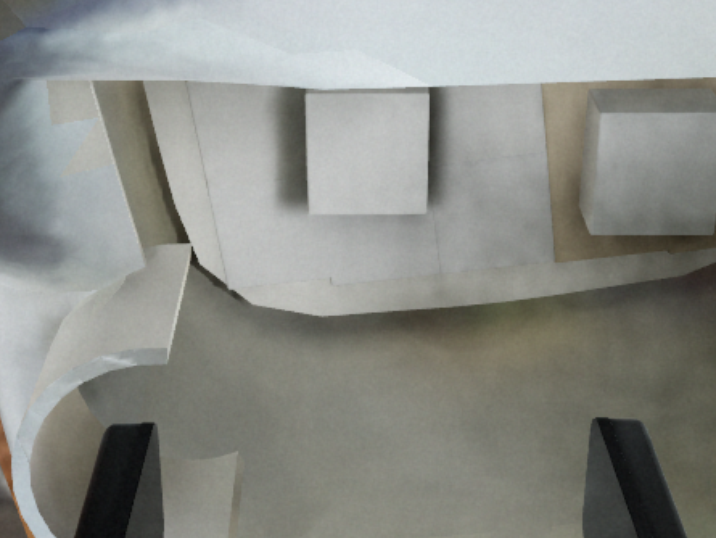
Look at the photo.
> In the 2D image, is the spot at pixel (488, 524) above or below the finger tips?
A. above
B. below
B.
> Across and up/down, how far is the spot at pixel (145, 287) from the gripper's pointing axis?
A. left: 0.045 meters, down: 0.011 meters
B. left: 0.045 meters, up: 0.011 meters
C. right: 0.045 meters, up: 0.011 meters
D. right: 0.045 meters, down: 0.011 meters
A.
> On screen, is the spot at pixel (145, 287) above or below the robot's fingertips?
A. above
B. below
A.
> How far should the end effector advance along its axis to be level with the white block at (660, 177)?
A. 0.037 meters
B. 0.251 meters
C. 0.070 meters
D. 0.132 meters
B.
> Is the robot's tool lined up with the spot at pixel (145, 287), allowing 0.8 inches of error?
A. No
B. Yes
A.
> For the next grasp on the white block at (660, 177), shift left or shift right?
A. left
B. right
B.
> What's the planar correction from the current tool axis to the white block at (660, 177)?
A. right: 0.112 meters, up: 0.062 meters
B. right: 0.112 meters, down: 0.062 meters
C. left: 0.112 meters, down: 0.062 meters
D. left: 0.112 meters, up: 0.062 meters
B.
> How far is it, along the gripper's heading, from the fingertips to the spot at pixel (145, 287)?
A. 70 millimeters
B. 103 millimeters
A.
